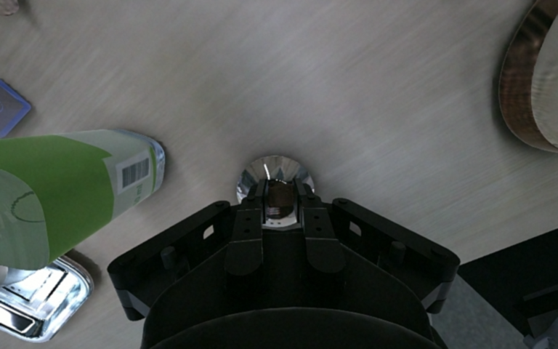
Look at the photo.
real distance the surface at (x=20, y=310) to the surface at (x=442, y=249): 502 millimeters
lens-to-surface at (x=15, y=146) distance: 90 millimeters
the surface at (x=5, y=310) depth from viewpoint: 251 millimeters
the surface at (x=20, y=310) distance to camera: 257 millimeters
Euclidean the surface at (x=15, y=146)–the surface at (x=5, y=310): 363 millimeters
